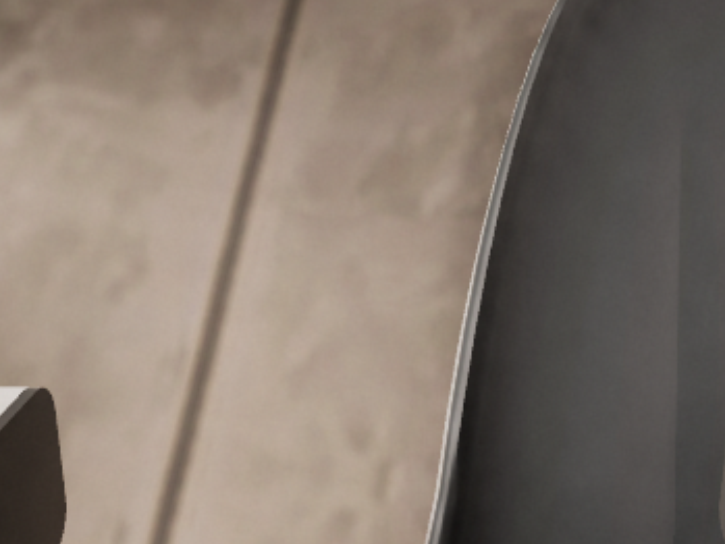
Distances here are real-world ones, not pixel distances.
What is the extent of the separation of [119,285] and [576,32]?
11.2cm

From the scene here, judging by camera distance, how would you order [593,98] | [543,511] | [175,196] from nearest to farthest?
[543,511] → [593,98] → [175,196]

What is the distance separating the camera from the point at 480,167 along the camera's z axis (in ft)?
0.668

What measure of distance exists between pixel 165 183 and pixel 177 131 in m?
0.013

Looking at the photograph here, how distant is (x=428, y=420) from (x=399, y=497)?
0.017 meters

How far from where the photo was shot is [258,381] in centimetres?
19.3

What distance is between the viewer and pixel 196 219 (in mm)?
203

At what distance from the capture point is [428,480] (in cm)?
18.5

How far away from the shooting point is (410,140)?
20.6 centimetres

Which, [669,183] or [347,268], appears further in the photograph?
[347,268]

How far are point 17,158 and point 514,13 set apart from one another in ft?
0.398

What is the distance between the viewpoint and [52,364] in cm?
19.6

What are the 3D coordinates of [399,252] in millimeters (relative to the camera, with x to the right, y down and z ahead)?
(8, -4, 199)

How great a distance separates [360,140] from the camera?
0.678 feet

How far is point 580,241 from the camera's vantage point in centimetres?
17.4

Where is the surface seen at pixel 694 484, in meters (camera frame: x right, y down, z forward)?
(0.060, 0.039, 0.161)

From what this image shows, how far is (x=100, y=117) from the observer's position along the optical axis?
21.1cm

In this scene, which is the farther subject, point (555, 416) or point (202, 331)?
point (202, 331)

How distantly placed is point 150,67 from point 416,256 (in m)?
0.078

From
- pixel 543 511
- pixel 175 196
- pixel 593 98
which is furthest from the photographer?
pixel 175 196

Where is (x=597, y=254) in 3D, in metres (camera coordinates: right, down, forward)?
(0.046, -0.003, 0.173)

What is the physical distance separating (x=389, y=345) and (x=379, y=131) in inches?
1.98
